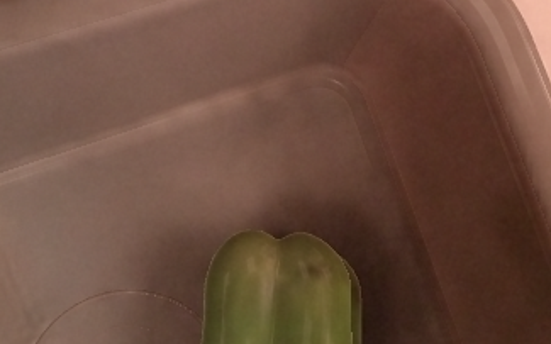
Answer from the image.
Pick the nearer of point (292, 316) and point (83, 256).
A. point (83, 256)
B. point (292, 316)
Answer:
B
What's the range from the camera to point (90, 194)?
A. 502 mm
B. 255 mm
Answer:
B
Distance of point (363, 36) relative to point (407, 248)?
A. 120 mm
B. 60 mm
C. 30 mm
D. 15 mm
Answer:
B
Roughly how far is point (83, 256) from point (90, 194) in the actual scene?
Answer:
18 mm
